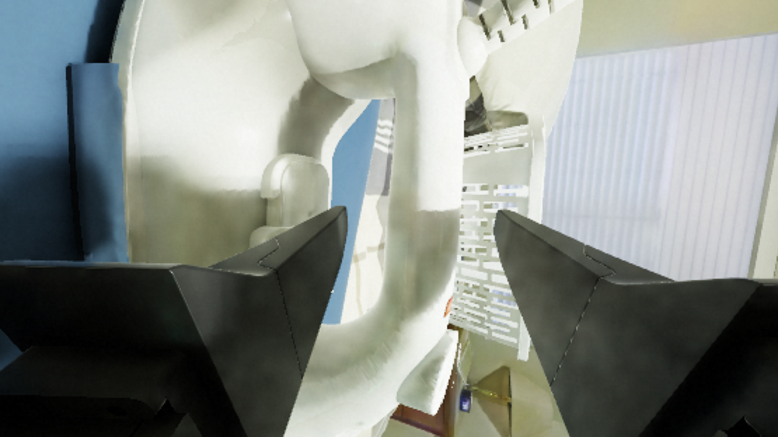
Prompt: Tell me how far the end effector's fingertips are from the iron at [269, 101]. Measure in cm. A rough figure will do. Number only.
Response: 8

Prompt: how far is point [367, 200] off the gripper centerline, left or right, in cm? A rough figure will do. Number only. Use signs: + is right.
Response: -5

Prompt: left or right of the jaws: point [292, 168]
Response: left

Prompt: Point [292, 168]: how far in front of the fingers, along the direction the hand points, in cm? A rough figure will do. Number only.
Response: 2

